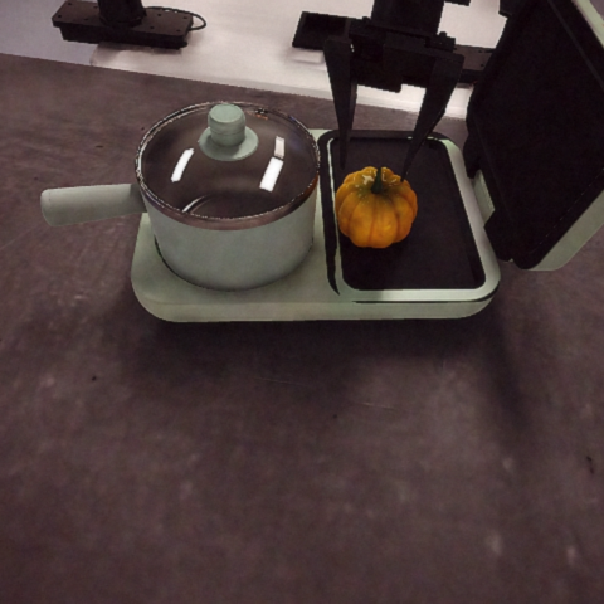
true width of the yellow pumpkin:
0.082 m
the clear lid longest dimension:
0.156 m
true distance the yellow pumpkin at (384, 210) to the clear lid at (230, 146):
0.153 m
